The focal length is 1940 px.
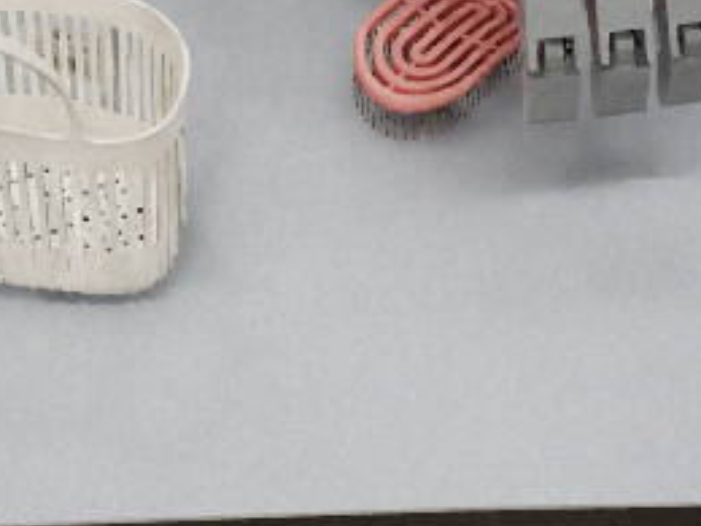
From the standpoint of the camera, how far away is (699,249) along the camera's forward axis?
3.112 feet

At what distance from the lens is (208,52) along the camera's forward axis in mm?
1049

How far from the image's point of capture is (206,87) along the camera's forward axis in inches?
40.45

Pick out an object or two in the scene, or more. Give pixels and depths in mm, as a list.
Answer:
- pink hairbrush [467, 17]: 1027 mm

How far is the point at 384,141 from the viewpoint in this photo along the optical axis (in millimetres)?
1000

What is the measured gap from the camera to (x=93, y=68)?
94.6 cm

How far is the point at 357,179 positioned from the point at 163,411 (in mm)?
179

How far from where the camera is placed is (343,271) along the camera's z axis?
36.62 inches

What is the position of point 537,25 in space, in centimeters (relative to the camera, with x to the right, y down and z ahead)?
(8.7, -11.1, 90.0)

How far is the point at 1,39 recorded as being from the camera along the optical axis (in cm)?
80.0

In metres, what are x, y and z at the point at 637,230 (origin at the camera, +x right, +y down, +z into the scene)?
(0.142, -0.016, 0.957)

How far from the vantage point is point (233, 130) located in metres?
1.003
